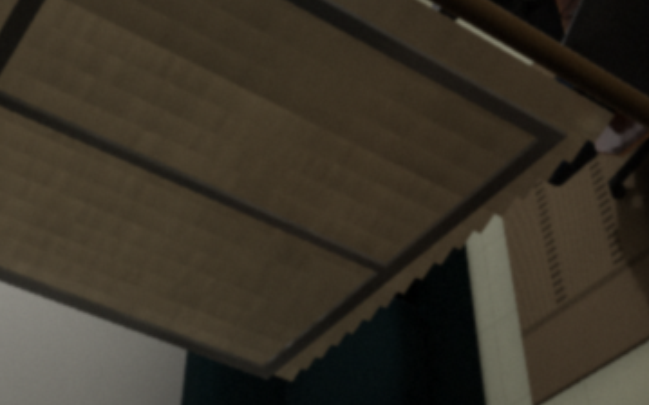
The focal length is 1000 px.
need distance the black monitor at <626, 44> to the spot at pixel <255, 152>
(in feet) About 2.7 feet.
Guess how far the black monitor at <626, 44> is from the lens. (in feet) About 7.1 feet.
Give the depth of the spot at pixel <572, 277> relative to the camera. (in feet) About 11.5 feet.
